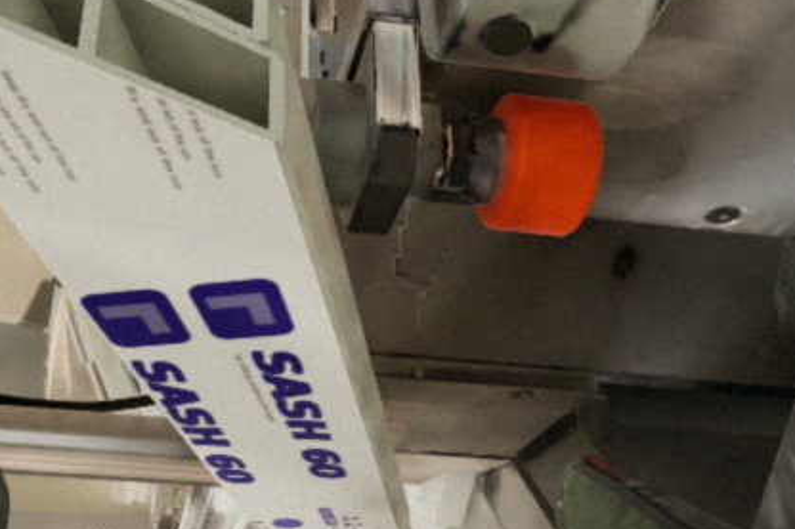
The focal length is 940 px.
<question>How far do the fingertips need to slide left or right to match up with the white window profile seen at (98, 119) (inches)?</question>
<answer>left by 1.1 inches</answer>
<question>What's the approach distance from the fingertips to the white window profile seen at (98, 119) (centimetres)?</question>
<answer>5.0 centimetres</answer>
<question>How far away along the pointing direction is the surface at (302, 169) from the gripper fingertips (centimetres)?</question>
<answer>6.4 centimetres</answer>
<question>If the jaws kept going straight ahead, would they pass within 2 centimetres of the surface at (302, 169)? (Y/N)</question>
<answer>Y</answer>
